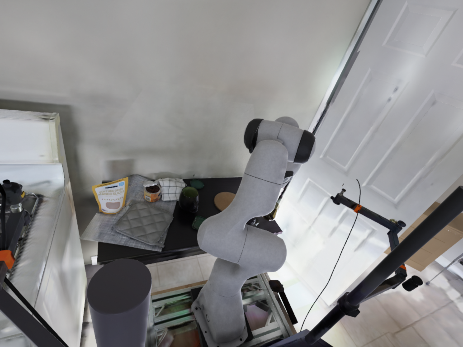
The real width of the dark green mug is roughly 10.2 centimeters.
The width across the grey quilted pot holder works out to 21.8 centimeters.
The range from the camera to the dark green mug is 116.9 centimeters.
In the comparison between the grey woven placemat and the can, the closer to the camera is the grey woven placemat.
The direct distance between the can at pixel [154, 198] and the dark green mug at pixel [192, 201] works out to 20.3 centimeters.
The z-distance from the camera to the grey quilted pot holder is 110.1 centimeters.
